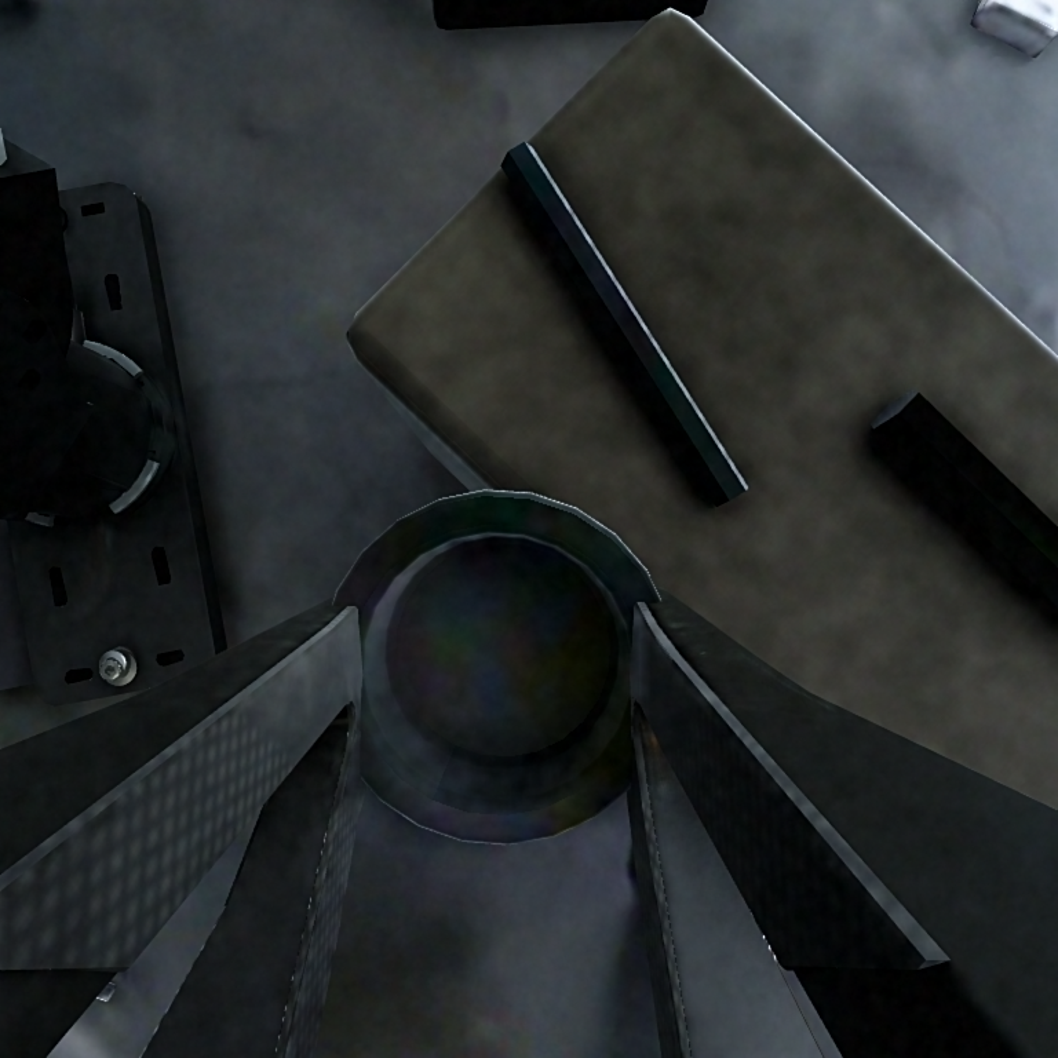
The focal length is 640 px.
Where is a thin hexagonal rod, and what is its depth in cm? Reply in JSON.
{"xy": [587, 270], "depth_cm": 13.3}
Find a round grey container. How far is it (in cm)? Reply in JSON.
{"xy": [491, 750], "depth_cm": 8.5}
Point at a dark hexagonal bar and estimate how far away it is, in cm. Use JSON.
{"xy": [909, 427], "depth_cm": 12.9}
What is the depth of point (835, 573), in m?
0.138
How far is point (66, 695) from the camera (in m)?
0.245
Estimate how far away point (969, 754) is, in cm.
13.6
